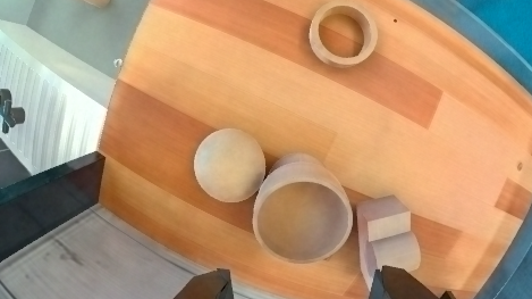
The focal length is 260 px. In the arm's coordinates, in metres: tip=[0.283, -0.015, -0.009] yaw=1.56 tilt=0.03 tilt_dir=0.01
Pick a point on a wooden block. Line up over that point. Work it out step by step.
Wooden block: pixel (390, 217)
Where the gripper would land: (298, 227)
Error right in the picture: about 0.056 m
Error up in the picture: about -0.003 m
Picture right, in the arm's axes = (cos(yaw), sin(yaw)) = (cos(1.56), sin(1.56)) = (0.011, 1.000)
Picture up, in the arm's axes = (-sin(yaw), cos(yaw)) = (-1.000, 0.011)
Move = error right * picture right + error up * picture up = 0.056 * (0.011, 1.000) + (-0.003) * (-1.000, 0.011) = (0.004, 0.056) m
Goal = tip + move = (0.283, -0.015) + (0.004, 0.056) = (0.287, 0.041) m
Distance to move = sqrt(0.004^2 + 0.056^2) = 0.056 m
Lined up already (within 0.02 m)? 0.056 >= 0.02, so no
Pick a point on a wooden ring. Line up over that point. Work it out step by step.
Wooden ring: pixel (346, 8)
Where the gripper would land: (298, 227)
Error right in the picture: about 0.031 m
Error up in the picture: about 0.123 m
Picture right, in the arm's axes = (cos(yaw), sin(yaw)) = (cos(1.56), sin(1.56)) = (0.011, 1.000)
Picture up, in the arm's axes = (-sin(yaw), cos(yaw)) = (-1.000, 0.011)
Move = error right * picture right + error up * picture up = 0.031 * (0.011, 1.000) + 0.123 * (-1.000, 0.011) = (-0.123, 0.032) m
Goal = tip + move = (0.283, -0.015) + (-0.123, 0.032) = (0.160, 0.017) m
Distance to move = sqrt((-0.123)^2 + 0.032^2) = 0.127 m
Lined up already (within 0.02 m)? 0.127 >= 0.02, so no
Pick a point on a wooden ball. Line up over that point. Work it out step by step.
Wooden ball: pixel (219, 156)
Where the gripper would land: (298, 227)
Error right in the picture: about -0.039 m
Error up in the picture: about 0.040 m
Picture right, in the arm's axes = (cos(yaw), sin(yaw)) = (cos(1.56), sin(1.56)) = (0.011, 1.000)
Picture up, in the arm's axes = (-sin(yaw), cos(yaw)) = (-1.000, 0.011)
Move = error right * picture right + error up * picture up = -0.039 * (0.011, 1.000) + 0.040 * (-1.000, 0.011) = (-0.040, -0.039) m
Goal = tip + move = (0.283, -0.015) + (-0.040, -0.039) = (0.243, -0.054) m
Distance to move = sqrt((-0.040)^2 + (-0.039)^2) = 0.056 m
Lined up already (within 0.02 m)? 0.056 >= 0.02, so no
